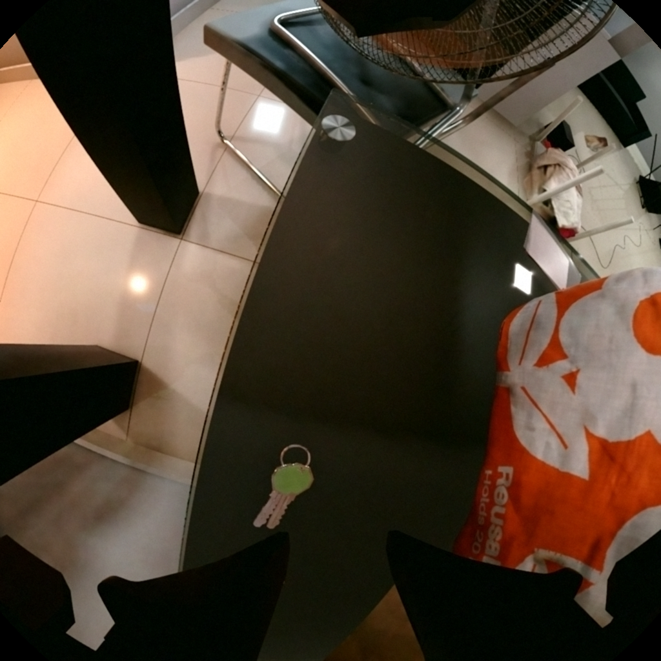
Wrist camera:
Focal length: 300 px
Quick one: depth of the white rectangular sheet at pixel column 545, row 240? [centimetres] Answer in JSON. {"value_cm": 27.2}
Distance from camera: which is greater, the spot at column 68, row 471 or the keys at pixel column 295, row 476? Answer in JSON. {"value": "spot at column 68, row 471"}
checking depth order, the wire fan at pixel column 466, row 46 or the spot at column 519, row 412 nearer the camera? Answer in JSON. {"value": "spot at column 519, row 412"}
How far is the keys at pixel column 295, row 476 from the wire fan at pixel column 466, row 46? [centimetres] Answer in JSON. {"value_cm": 50.2}
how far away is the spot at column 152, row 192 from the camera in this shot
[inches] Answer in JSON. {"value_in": 19.2}
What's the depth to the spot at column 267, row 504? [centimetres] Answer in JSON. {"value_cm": 17.7}
